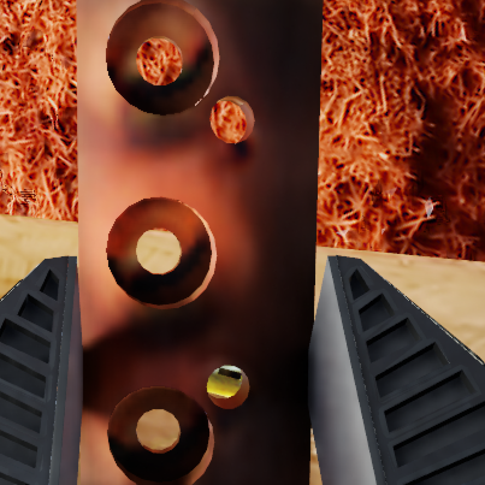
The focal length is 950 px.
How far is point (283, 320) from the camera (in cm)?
13.9
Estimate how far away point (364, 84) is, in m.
0.894
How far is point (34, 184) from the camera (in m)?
0.984
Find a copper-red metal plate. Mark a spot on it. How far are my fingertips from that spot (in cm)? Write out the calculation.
Where the fingertips would meet: pixel (197, 320), depth ≈ 13.7 cm
Copper-red metal plate: pixel (132, 329), depth ≈ 13.8 cm
Forward = object depth - fingertip depth = 13.8 - 13.7 = 0.1 cm
Right of the fingertips ≈ -0.9 cm
Down from the fingertips ≈ 0.1 cm
Total distance = √(forward² + right² + down²) = √(0.1² + (-0.9)² + 0.1²) = 0.9 cm
